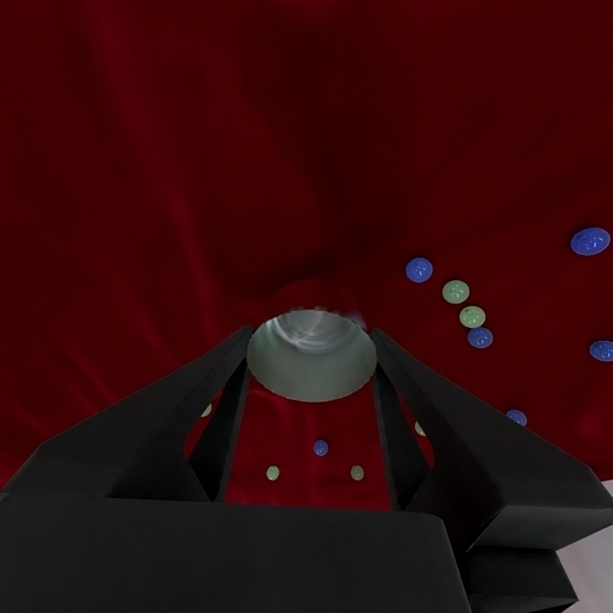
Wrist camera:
How far away from the viewer does the small tin located at (x=312, y=351) sit in cm? Say it as you would aloud. Answer: Fourteen centimetres
How far is the small tin located at (x=312, y=351) to the blue marble located at (x=476, y=336) in cm? Say it as you would aloud. Answer: Eleven centimetres
Give me the range from the camera to the blue marble located at (x=476, y=336). In cm, please. Say it as you would aloud. Answer: Seventeen centimetres
